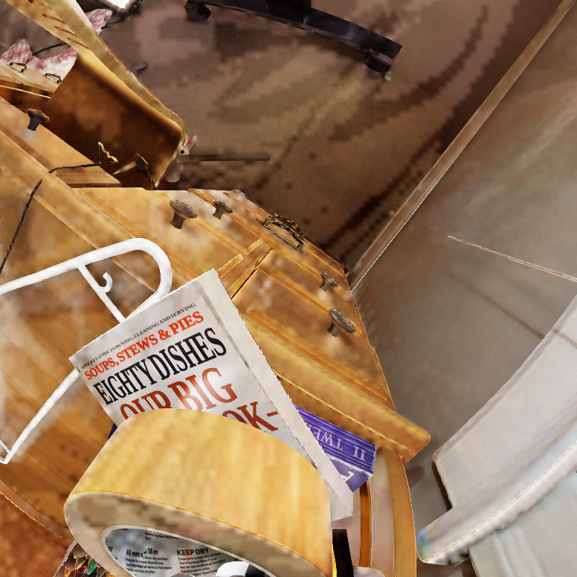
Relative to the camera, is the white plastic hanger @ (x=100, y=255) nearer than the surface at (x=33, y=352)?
Yes.
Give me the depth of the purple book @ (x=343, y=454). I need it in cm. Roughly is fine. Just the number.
19
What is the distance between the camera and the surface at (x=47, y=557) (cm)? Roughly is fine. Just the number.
28
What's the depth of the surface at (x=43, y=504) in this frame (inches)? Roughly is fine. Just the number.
12
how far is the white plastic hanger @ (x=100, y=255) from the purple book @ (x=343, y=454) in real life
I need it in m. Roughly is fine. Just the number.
0.20
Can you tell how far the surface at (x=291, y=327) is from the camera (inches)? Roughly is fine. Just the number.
10
